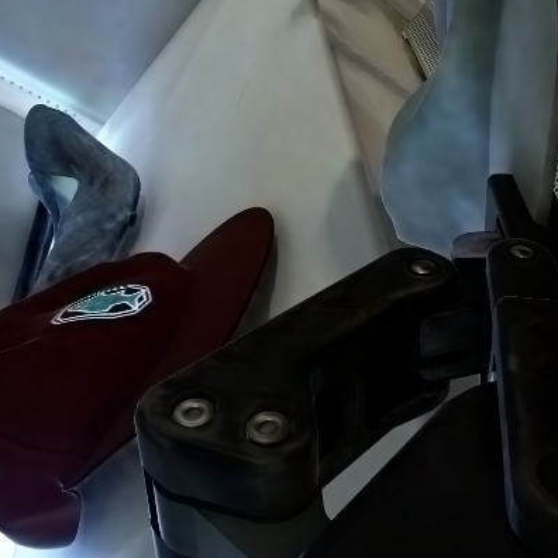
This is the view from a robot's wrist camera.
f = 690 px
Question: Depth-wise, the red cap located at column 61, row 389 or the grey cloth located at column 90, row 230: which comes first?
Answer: red cap

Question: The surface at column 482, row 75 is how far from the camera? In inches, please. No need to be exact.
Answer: 7

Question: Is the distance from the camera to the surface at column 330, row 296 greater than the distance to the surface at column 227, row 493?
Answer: Yes.

